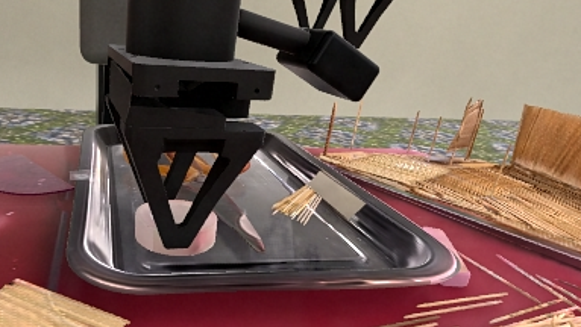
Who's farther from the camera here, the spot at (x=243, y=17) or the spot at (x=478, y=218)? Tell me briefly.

The spot at (x=478, y=218), by depth.

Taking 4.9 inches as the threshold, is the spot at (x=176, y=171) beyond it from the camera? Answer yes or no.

Yes

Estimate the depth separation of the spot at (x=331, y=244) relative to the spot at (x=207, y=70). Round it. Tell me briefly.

4 inches behind.

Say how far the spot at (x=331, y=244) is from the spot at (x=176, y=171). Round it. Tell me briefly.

Estimated: 4 inches.

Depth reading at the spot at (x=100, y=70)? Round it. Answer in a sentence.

I'd estimate 30 inches.

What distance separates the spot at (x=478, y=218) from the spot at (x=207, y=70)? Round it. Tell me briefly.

Straight line: 10 inches.

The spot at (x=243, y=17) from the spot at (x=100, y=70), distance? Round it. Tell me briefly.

25 inches

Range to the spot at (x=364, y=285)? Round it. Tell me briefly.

About 9 inches.

